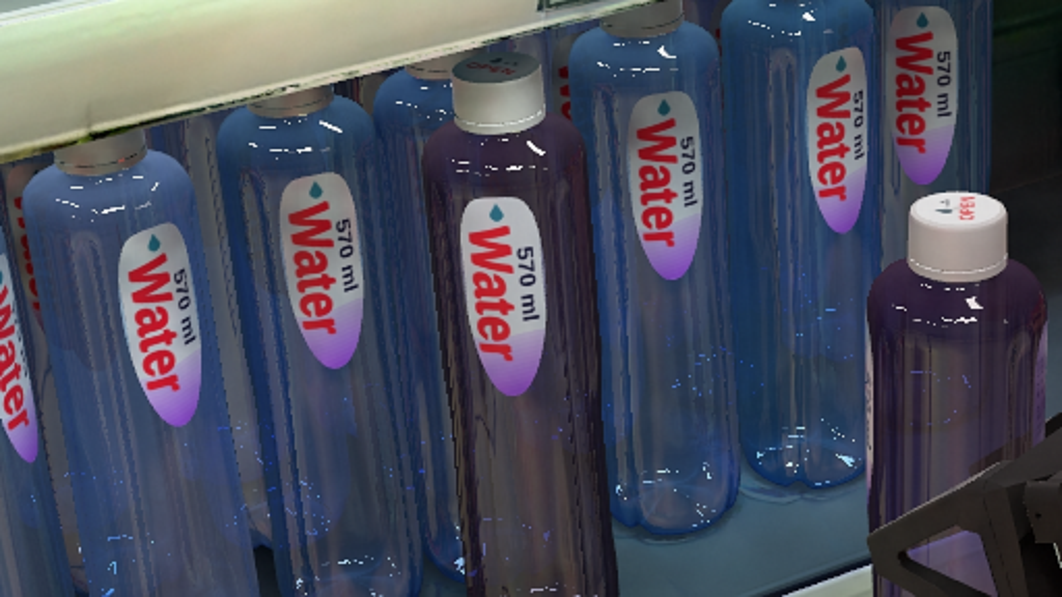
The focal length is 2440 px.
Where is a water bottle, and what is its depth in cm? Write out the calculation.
Pixel: (144, 301)
Opposite edges: (54, 387), (219, 359)
Apparent size = sqrt((219 - 54)^2 + (387 - 359)^2) = 167 px
Actual size ≈ 6.0 cm
Distance = focal length * actual size / apparent size = 2440 * 6.0 / 167 = 87.7 cm
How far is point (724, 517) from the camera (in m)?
1.018
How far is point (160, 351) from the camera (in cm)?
85.7
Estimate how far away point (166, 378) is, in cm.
86.2
